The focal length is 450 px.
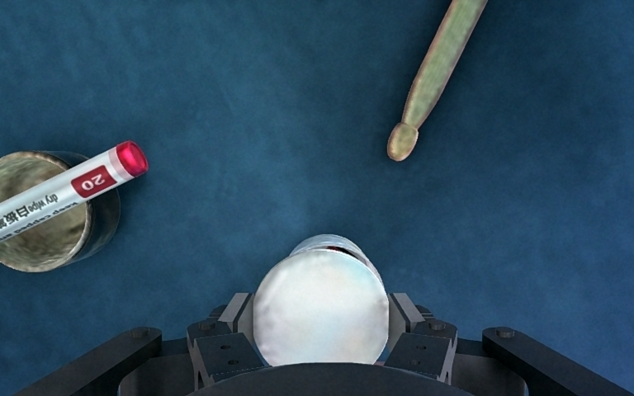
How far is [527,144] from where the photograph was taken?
25.1 centimetres

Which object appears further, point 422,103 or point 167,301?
point 167,301

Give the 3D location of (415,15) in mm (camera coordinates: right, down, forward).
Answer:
(54, -99, 246)

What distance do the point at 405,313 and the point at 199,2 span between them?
0.20 meters

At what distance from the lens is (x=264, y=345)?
0.584ft

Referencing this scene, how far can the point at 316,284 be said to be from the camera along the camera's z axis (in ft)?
0.58

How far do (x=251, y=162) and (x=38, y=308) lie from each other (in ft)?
0.49

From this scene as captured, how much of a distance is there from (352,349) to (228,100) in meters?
0.15

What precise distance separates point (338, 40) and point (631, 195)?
185 mm

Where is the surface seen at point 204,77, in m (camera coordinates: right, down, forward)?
(-0.062, -0.067, 0.249)

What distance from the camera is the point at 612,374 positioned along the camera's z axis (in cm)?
26.0

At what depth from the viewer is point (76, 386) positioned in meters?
0.10

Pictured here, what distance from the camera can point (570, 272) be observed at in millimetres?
256

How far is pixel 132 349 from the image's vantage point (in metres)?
0.12

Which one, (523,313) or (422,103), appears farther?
(523,313)

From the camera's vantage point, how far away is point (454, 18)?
0.23 m
